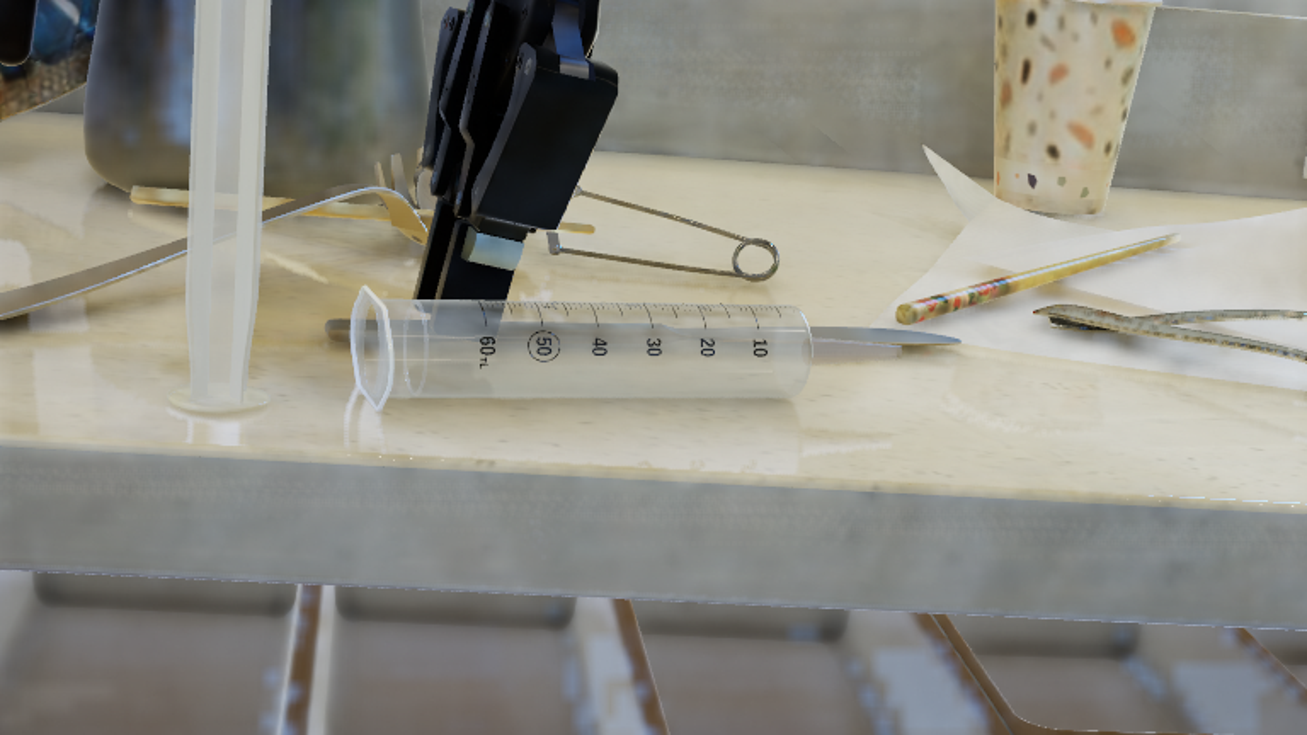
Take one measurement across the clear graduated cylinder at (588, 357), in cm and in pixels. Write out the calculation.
True span ≈ 14.3 cm
Edges: (350, 347), (809, 368)
Span in pixels = √((809 − 350)² + (368 − 347)²) = 459 px
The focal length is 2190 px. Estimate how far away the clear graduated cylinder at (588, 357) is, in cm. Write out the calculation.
Distance from the camera = focal length × true span / span in pixels = 2190 × 14.3 / 459 = 68.2 cm
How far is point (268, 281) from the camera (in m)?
0.810
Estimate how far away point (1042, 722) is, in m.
0.890
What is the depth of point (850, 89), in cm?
122.8
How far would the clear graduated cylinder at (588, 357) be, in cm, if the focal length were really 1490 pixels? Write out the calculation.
Distance from the camera = focal length × true span / span in pixels = 1490 × 14.3 / 459 = 46.4 cm
